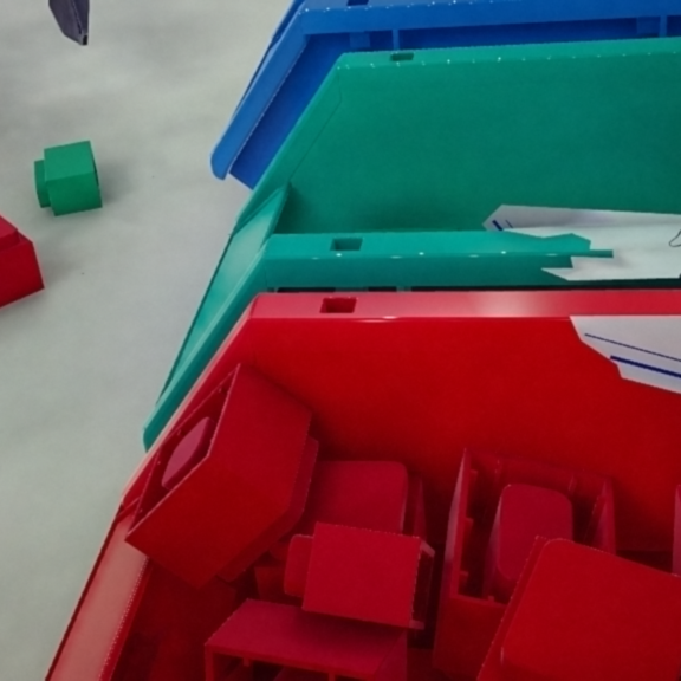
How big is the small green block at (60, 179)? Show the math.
Actual span ~ 2.4 cm
Opposite edges: (35, 185), (96, 173)
Span in the image = sqrt((96 - 35)**2 + (185 - 173)**2) = 62 px
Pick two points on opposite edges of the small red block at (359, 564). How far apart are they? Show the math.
Actual span ~ 1.5 cm
Opposite edges: (351, 618), (365, 529)
Span in the image = sqrt((365 - 351)**2 + (618 - 529)**2) = 90 px
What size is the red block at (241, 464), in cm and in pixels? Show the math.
Actual span ~ 4.3 cm
Opposite edges: (168, 569), (290, 396)
Span in the image = sqrt((290 - 168)**2 + (569 - 396)**2) = 212 px
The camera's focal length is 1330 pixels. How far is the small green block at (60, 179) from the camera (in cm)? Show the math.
Distance = focal length * actual span / span in the image = 1330 * 2.4 / 62 = 51.5 cm
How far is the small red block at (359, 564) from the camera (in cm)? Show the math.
Distance = focal length * actual span / span in the image = 1330 * 1.5 / 90 = 22.2 cm
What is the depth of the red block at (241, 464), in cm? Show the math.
Distance = focal length * actual span / span in the image = 1330 * 4.3 / 212 = 27.0 cm
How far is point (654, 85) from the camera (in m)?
0.365
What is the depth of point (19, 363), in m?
0.423
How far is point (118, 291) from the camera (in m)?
0.453
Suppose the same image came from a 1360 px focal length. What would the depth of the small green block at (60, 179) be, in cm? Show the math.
Distance = focal length * actual span / span in the image = 1360 * 2.4 / 62 = 52.6 cm
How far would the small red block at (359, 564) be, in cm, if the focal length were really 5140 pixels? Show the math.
Distance = focal length * actual span / span in the image = 5140 * 1.5 / 90 = 85.7 cm
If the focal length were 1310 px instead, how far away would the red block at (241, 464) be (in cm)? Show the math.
Distance = focal length * actual span / span in the image = 1310 * 4.3 / 212 = 26.6 cm
